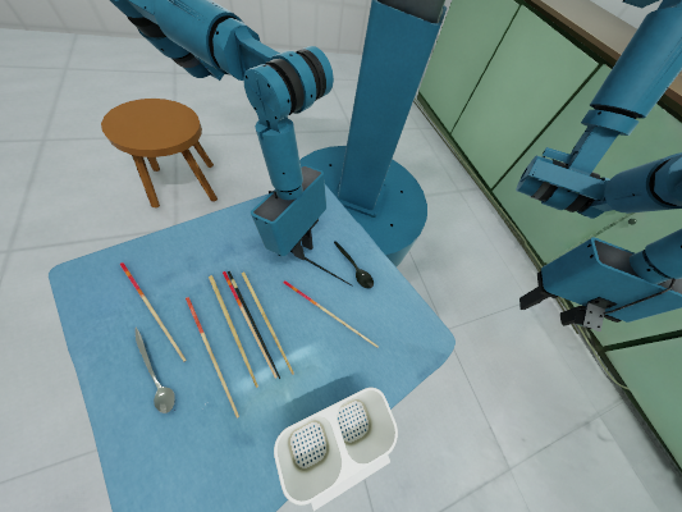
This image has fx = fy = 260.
**Question:** Camera-to-silver spoon at (x=168, y=398) range (mm)?
**Answer:** Looks like 431 millimeters.

**Question:** From the camera, how far is the stool at (x=173, y=126) (mm)?
**Answer:** 1015 millimeters.

**Question:** I need to know which of the point at (x=195, y=494) and the point at (x=663, y=213) is farther from the camera.
**Answer:** That would be the point at (x=663, y=213).

**Question:** Roughly how far is the stool at (x=173, y=126) from the point at (x=282, y=237) in the actual scene (mm)?
**Answer:** Close to 907 millimeters.

